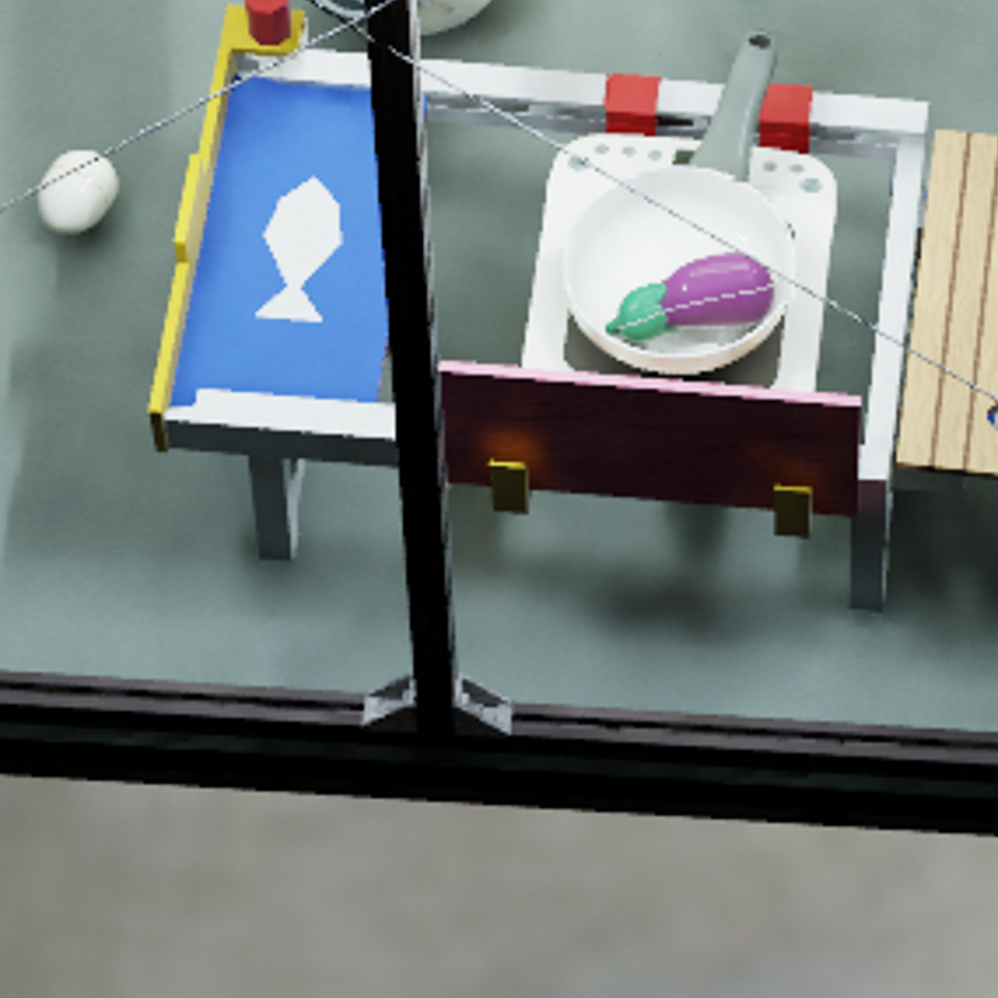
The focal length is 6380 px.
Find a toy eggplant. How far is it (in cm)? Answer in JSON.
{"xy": [653, 313], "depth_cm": 324.7}
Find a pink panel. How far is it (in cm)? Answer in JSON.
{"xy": [670, 439], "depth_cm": 319.9}
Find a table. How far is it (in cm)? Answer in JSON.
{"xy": [274, 495], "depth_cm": 329.3}
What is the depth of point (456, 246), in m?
3.469
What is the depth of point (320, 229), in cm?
332.4
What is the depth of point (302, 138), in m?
3.358
